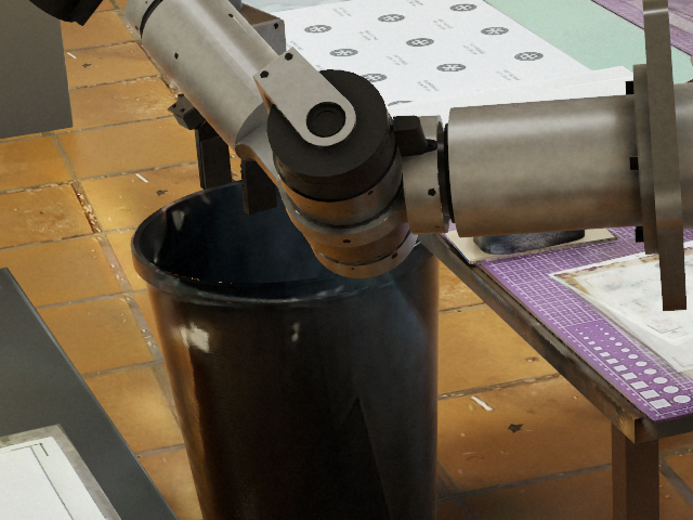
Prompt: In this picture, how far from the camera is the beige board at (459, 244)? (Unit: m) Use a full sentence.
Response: The distance from the camera to the beige board at (459, 244) is 1.97 metres.

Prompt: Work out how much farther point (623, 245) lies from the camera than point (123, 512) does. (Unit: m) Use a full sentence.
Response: The difference in camera distance, point (623, 245) minus point (123, 512), is 0.65 metres.

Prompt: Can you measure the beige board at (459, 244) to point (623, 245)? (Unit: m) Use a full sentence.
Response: The distance from the beige board at (459, 244) to point (623, 245) is 0.15 metres.

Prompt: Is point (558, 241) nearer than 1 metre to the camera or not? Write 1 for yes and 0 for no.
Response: 0

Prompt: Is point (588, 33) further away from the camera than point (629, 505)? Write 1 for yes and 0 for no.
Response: 1

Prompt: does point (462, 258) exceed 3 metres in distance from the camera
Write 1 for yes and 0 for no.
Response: 0

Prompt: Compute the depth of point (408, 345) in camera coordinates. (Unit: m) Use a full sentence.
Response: Measured from the camera, point (408, 345) is 2.67 metres away.

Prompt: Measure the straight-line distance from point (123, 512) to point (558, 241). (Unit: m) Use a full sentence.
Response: A straight line from point (123, 512) to point (558, 241) would be 0.74 metres long.

